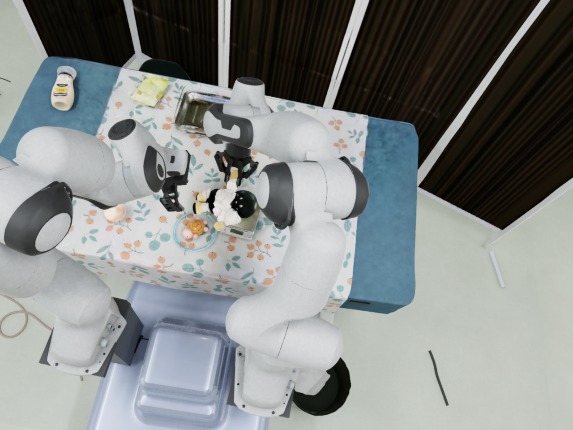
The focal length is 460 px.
Is the orange turtle toy at pixel (194, 227) farther from the camera than the yellow-green packet at pixel (153, 86)?
Answer:
No
depth from camera for the mayonnaise bottle at pixel (59, 96)
(Unit: metres)
Answer:
Approx. 1.54 meters
Camera-wise, the black white plush toy at pixel (227, 197) or pixel (307, 14), which is closer?
Answer:
The black white plush toy at pixel (227, 197)
As seen in the photo, which lies farther from the camera: pixel (191, 45) or pixel (186, 92)?
Answer:
Pixel (191, 45)
Pixel (30, 91): more than 0.89 meters from the lens or not?
Answer:
Yes
